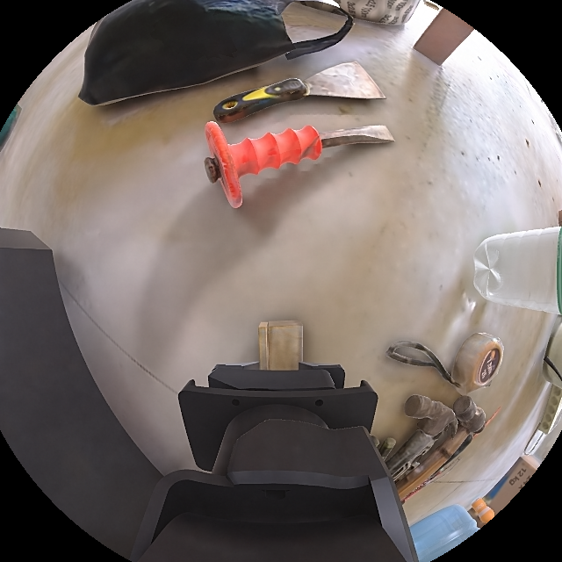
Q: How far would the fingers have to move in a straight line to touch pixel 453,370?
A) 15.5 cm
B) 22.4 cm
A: B) 22.4 cm
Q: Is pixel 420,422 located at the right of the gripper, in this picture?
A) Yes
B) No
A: A) Yes
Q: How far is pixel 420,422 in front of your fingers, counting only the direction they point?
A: 1.0 cm.
